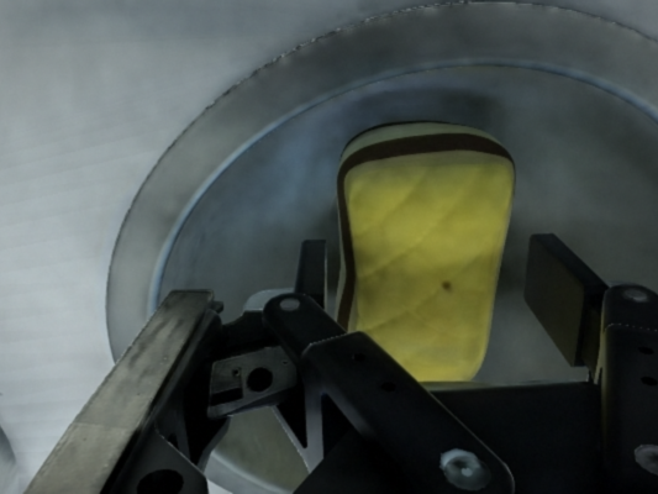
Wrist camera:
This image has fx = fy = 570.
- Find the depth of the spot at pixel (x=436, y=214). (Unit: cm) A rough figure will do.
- 15 cm
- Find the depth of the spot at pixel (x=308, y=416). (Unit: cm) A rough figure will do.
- 11 cm
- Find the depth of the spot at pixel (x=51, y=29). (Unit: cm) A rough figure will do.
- 10 cm
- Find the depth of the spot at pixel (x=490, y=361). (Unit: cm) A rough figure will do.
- 21 cm
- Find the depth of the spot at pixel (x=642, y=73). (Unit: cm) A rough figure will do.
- 11 cm
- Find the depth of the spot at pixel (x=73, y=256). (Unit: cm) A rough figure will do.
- 13 cm
